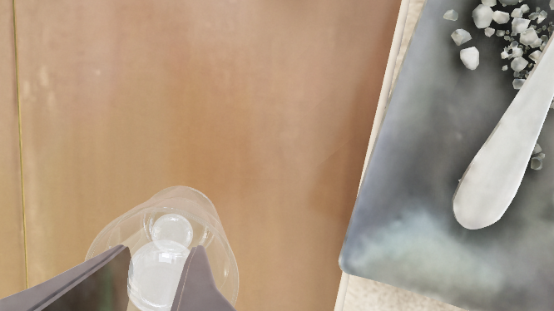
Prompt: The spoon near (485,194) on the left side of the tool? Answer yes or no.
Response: no

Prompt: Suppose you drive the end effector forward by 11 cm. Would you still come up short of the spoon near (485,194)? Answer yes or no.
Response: no

